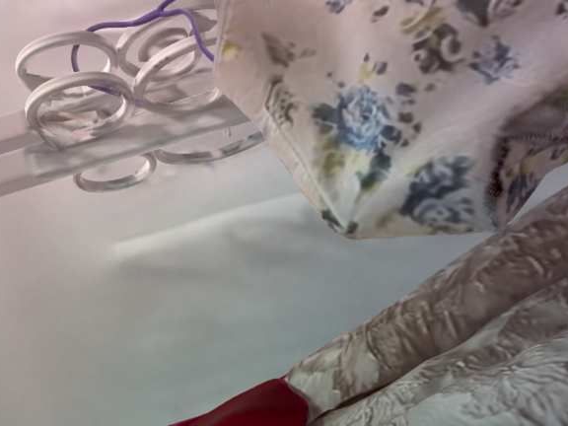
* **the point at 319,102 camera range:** 57.0 cm
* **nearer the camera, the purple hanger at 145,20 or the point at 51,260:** the purple hanger at 145,20
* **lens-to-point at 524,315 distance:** 66.1 cm
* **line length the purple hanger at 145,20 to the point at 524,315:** 37.7 cm
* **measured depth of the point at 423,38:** 55.3 cm
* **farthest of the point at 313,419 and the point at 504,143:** the point at 313,419
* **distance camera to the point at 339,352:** 75.4 cm
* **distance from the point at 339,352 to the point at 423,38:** 32.0 cm
